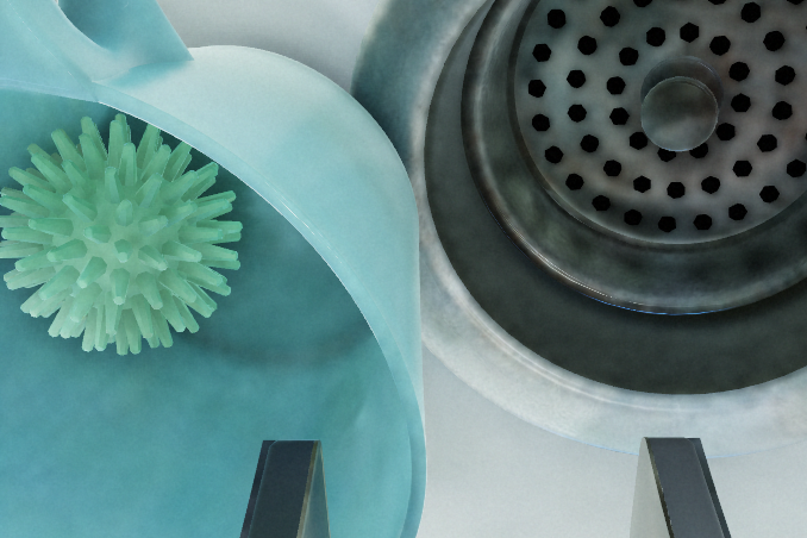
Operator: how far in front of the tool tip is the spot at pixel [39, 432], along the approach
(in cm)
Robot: 4.0 centimetres.
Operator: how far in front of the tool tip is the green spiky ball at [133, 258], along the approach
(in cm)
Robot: 4.1 centimetres.
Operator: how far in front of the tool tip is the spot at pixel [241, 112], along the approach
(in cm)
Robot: 1.8 centimetres.
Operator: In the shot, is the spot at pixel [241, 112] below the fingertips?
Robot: No.
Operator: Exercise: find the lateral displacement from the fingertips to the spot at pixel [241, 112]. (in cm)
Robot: Left 3.1 centimetres.
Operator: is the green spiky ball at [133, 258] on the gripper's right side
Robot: No.
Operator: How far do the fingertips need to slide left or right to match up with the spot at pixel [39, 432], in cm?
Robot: Left 7.7 centimetres.
